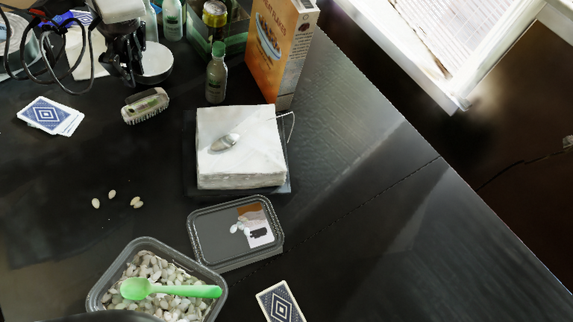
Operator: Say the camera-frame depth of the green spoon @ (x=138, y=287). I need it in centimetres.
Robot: About 59.0 centimetres.
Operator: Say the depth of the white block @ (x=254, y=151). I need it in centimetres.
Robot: About 73.6 centimetres.
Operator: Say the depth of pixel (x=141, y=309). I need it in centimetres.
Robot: About 58.7 centimetres.
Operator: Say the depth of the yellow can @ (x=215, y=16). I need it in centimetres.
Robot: About 85.5 centimetres.
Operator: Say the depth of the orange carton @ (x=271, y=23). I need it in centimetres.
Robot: About 79.8 centimetres.
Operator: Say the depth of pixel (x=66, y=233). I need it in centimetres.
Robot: About 65.9 centimetres.
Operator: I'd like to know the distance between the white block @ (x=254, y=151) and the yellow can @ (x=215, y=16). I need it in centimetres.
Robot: About 35.5 centimetres.
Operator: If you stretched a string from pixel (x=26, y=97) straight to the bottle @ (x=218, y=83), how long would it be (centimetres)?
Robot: About 41.0 centimetres.
